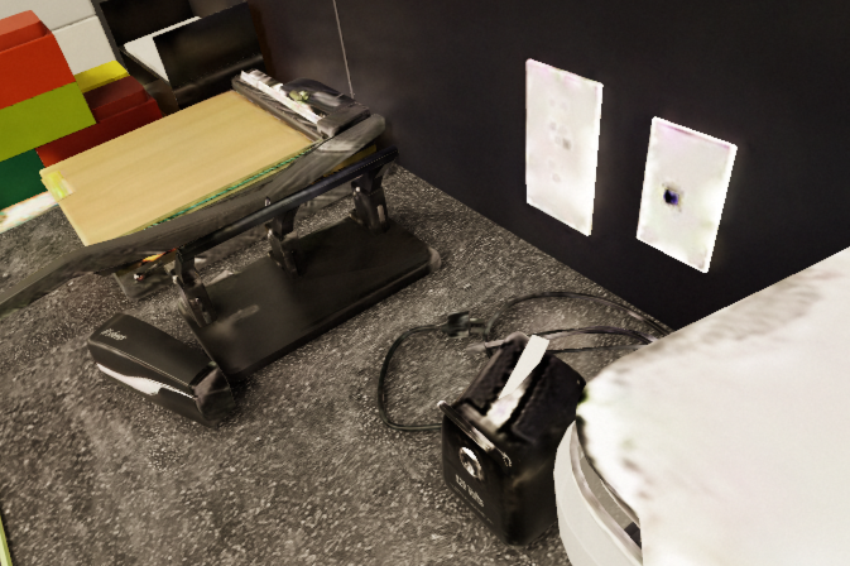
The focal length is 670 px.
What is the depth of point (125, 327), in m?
0.620
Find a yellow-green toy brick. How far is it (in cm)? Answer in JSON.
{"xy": [49, 119], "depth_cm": 95.7}
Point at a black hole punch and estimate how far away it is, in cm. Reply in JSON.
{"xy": [371, 264], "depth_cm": 71.9}
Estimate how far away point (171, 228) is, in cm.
75.3
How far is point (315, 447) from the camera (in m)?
0.573
